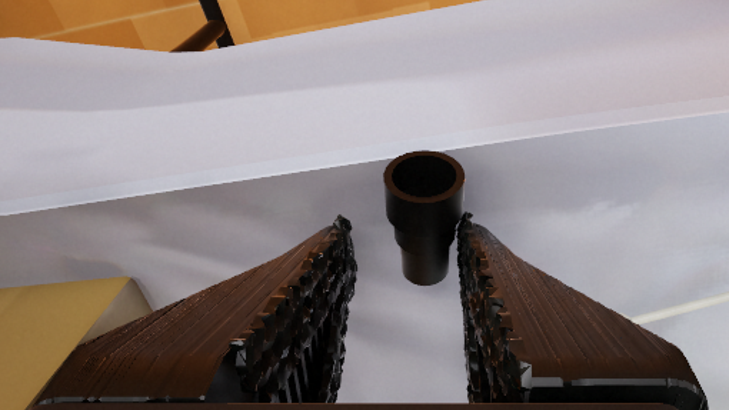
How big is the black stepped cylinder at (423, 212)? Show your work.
Real size ~ 3.4 cm
Edge pixels: (423, 150), (423, 285)
Apparent size = 285 - 150 = 135 px
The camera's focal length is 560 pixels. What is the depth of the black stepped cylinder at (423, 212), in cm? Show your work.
Distance from the camera = focal length * real size / apparent size = 560 * 3.4 / 135 = 14.1 cm
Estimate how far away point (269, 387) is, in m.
0.076
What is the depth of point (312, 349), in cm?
11.6
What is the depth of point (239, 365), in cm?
6.7
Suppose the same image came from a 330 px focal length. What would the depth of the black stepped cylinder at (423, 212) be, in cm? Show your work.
Distance from the camera = focal length * real size / apparent size = 330 * 3.4 / 135 = 8.3 cm
